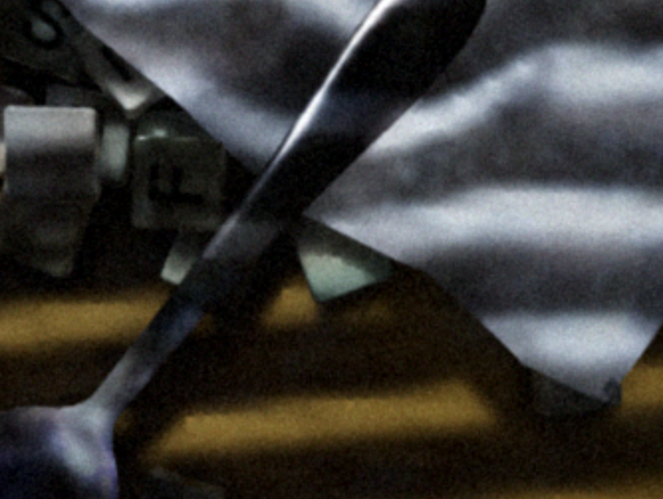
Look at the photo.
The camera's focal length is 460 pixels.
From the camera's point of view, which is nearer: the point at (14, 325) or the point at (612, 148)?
point at (14, 325)

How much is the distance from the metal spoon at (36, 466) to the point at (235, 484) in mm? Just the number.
47

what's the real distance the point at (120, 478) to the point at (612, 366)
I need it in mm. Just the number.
113

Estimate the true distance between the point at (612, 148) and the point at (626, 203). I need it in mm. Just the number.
12

